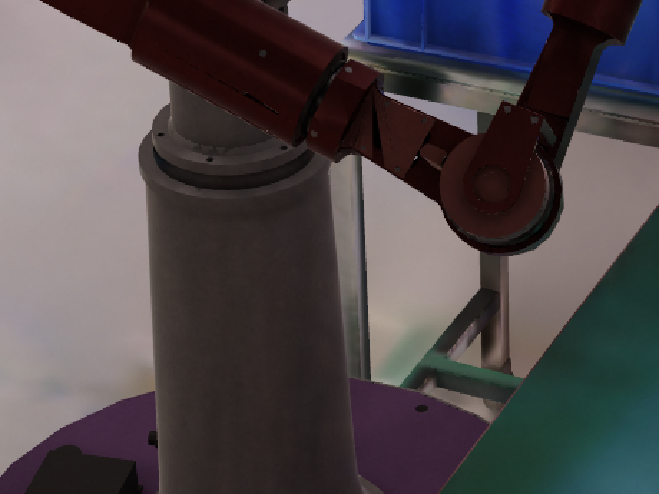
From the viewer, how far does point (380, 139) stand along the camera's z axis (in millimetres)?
1853

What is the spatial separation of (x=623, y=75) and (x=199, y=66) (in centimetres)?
85.9

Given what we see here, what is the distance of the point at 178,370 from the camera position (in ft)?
8.00

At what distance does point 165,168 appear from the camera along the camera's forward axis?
7.734 feet

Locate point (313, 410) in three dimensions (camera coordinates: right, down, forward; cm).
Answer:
(-1.4, 13.8, 245.3)

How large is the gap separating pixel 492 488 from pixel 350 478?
695mm

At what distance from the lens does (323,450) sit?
2.48 metres

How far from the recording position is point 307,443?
2.46 metres

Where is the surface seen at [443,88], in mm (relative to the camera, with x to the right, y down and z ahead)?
(105, -147, 2668)

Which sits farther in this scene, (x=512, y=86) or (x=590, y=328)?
(x=512, y=86)

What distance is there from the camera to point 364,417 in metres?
2.78

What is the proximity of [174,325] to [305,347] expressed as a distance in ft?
0.37

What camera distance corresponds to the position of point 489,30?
2660mm

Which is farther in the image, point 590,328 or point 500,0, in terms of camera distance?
point 500,0

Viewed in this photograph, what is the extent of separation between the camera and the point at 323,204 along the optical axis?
2385 millimetres

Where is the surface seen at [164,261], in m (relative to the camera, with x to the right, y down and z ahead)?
(-0.137, 0.012, 2.393)

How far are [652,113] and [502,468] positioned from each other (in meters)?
0.80

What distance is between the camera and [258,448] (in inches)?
96.41

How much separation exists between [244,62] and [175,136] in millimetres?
535

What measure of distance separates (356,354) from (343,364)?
0.40 meters
